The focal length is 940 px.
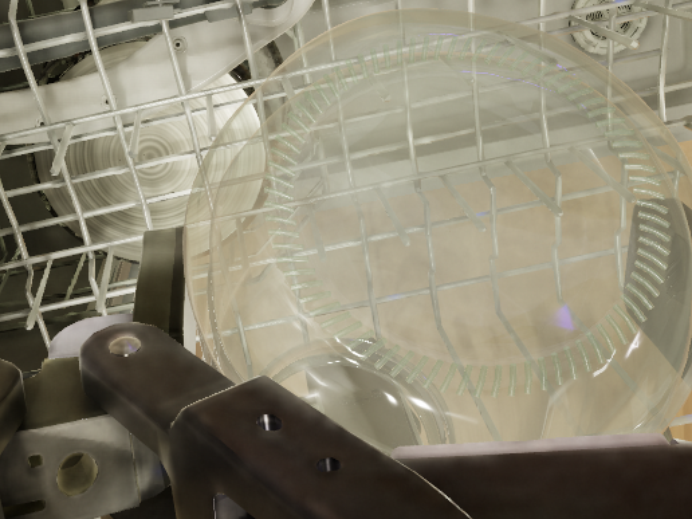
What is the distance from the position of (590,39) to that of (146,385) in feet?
3.069

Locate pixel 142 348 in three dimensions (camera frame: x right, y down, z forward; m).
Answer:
(-0.025, 0.011, 0.116)

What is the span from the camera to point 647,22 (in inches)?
38.54

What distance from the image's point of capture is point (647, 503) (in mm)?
96

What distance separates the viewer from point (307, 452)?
0.301ft

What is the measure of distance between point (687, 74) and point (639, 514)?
98.3 centimetres

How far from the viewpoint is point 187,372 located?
11.1 cm

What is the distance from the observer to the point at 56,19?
502 mm

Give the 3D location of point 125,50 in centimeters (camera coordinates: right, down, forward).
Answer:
(-17.1, -16.2, 70.6)

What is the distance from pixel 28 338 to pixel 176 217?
0.568 ft

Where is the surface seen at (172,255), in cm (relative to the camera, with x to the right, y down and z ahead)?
(-2.7, -0.1, 14.4)

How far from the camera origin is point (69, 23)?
0.503 metres

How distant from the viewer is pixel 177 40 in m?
0.555

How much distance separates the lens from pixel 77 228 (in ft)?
2.513

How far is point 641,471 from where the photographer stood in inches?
3.97
